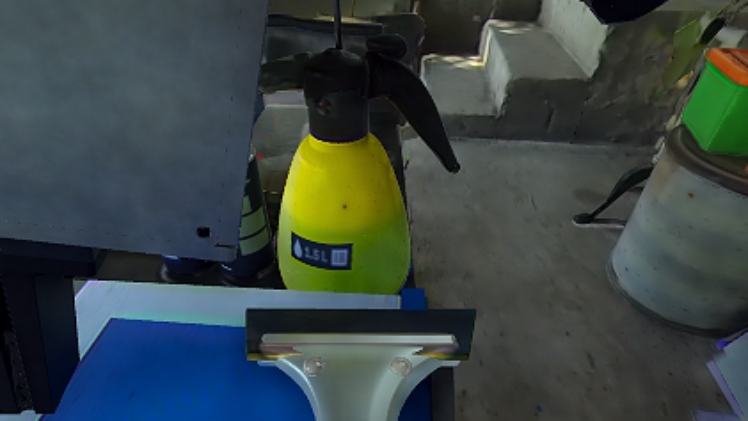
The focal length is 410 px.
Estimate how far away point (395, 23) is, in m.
0.740
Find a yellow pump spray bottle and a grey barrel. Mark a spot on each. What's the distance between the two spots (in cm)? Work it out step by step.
Yellow pump spray bottle: at (342, 238), depth ~ 35.4 cm
Grey barrel: at (741, 237), depth ~ 93.6 cm
Difference in the image plane ~ 88.2 cm
Depth difference = 93.6 - 35.4 = 58.2 cm
Total distance = sqrt(difference in the image plane**2 + depth difference**2) = sqrt(88.2**2 + 58.2**2) = 105.7 cm
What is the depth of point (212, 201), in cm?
11.8
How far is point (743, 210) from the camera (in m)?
0.909
